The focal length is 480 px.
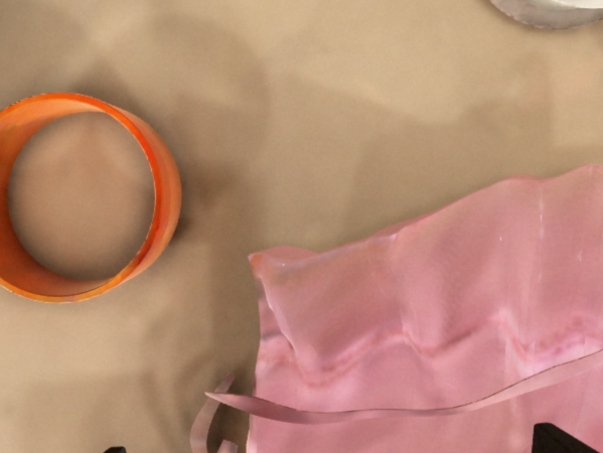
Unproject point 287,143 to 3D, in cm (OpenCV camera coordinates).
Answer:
(-0.5, -2.6, 14.5)

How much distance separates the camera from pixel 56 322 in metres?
0.150

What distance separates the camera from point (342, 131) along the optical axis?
14.5 cm

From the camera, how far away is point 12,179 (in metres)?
0.146

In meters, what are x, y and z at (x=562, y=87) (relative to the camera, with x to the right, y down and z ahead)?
(0.078, -0.042, 0.143)

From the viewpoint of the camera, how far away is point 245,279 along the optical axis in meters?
0.149

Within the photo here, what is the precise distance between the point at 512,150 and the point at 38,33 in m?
0.149

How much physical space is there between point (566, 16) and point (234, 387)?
14.8 centimetres

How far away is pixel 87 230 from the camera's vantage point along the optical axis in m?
0.148

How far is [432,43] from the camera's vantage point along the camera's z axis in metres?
0.142

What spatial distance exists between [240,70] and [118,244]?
0.212ft

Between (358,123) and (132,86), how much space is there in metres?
0.070

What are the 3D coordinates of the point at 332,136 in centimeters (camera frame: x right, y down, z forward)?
(0.9, -2.8, 14.5)

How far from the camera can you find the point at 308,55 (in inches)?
5.61

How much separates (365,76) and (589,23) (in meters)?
0.067

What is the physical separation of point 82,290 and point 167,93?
6.2cm

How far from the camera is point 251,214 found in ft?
0.482

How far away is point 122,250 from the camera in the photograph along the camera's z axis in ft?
0.486
